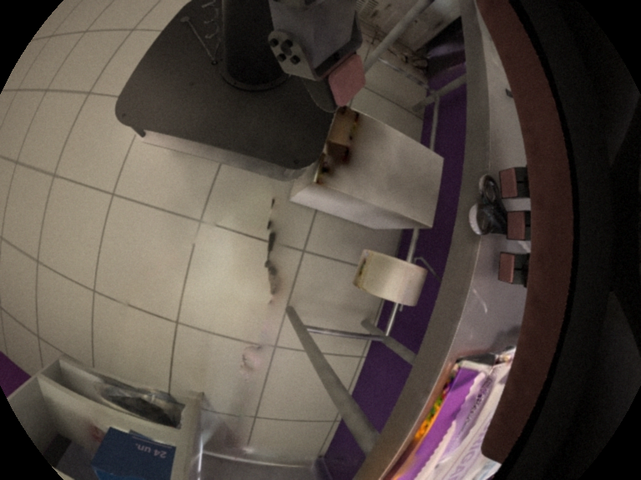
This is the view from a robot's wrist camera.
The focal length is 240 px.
dist the point at (429,384) to the point at (484,154)?
A: 225 mm
B: 405 mm
A
I'd like the distance from the camera to the point at (484,154).
A: 123 mm
B: 190 mm
B
What's the distance to the point at (429,384) from the camera position?
A: 97 mm
B: 178 mm
B
Depth check: which is nearer the camera, the point at (254,76) or the point at (496,139)?
A: the point at (254,76)
B: the point at (496,139)
B
Estimate the distance between the camera and the point at (359,88).
A: 55 mm
B: 103 mm
B
Need to know how much deeper the point at (401,166) is than the point at (508,128).
A: 318 mm
B: 700 mm
C: 472 mm
C
